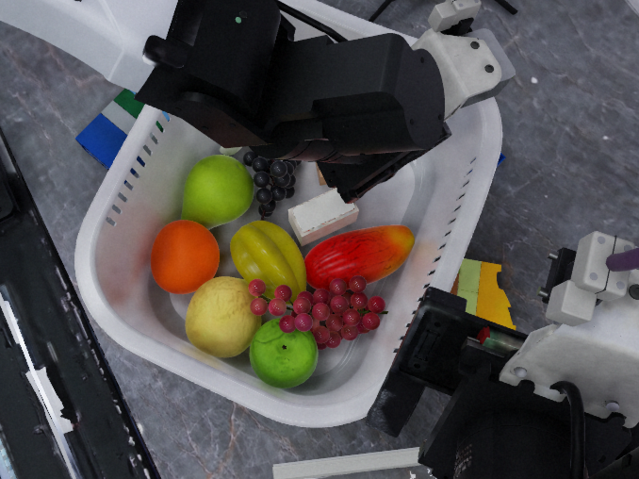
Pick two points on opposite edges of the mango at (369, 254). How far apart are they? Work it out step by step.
True size: about 11.0 cm
Edges: (306, 271), (414, 243)
Apparent size = sqrt((414 - 306)^2 + (271 - 243)^2) = 112 px
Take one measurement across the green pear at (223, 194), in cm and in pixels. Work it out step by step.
True size: about 6.8 cm
Edges: (185, 180), (250, 204)
Apparent size = sqrt((250 - 185)^2 + (204 - 180)^2) = 69 px
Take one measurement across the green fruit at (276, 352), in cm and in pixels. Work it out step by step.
True size: about 6.4 cm
Edges: (251, 342), (315, 368)
Apparent size = sqrt((315 - 251)^2 + (368 - 342)^2) = 69 px
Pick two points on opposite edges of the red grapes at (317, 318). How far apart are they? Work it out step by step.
True size: about 6.0 cm
Edges: (317, 289), (319, 349)
Apparent size = sqrt((319 - 317)^2 + (349 - 289)^2) = 60 px
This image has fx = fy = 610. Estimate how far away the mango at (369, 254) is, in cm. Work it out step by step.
Depth = focal length * true size / apparent size = 610 * 11.0 / 112 = 59.9 cm
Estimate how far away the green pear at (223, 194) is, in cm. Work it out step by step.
Depth = focal length * true size / apparent size = 610 * 6.8 / 69 = 60.1 cm
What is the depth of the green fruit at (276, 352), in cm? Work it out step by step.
Depth = focal length * true size / apparent size = 610 * 6.4 / 69 = 56.6 cm
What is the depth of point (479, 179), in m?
0.499
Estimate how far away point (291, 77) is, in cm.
35.7
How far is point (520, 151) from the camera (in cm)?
66.5
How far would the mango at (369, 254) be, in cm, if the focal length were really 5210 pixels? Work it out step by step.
Depth = focal length * true size / apparent size = 5210 * 11.0 / 112 = 511.7 cm
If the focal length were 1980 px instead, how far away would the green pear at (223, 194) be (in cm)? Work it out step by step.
Depth = focal length * true size / apparent size = 1980 * 6.8 / 69 = 195.1 cm
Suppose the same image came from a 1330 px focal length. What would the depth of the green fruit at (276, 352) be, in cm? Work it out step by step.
Depth = focal length * true size / apparent size = 1330 * 6.4 / 69 = 123.4 cm
